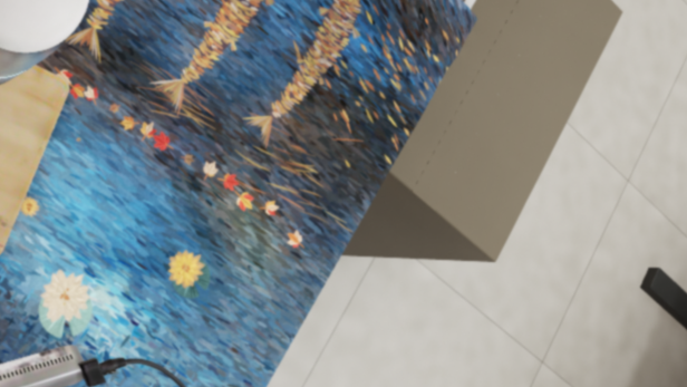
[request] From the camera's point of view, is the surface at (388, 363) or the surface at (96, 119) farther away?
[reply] the surface at (388, 363)
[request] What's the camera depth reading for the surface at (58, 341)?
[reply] 104.3 cm
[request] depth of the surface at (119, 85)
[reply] 109.9 cm
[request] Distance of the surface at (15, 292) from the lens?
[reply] 101.6 cm
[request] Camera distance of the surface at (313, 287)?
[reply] 124.2 cm
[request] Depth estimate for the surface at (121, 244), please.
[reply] 109.1 cm
